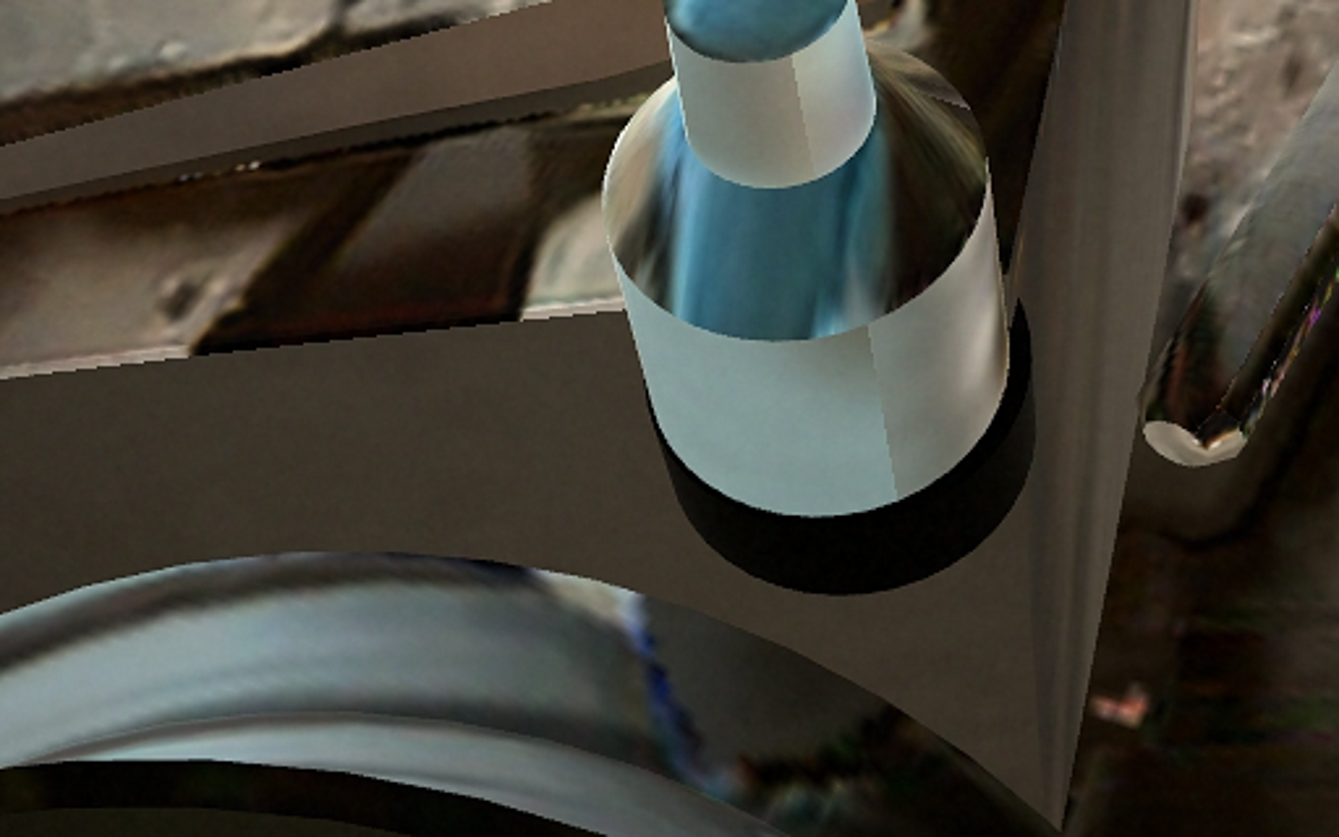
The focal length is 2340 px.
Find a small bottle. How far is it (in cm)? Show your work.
Location: (843, 370)
Endpoints: (630, 322), (998, 246)
Size in the image = sqrt((998 - 630)**2 + (322 - 246)**2) = 376 px
True size ~ 4.9 cm
Depth = focal length * true size / size in the image = 2340 * 4.9 / 376 = 30.5 cm
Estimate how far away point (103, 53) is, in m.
0.350
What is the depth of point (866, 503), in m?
0.321
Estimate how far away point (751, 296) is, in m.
0.288
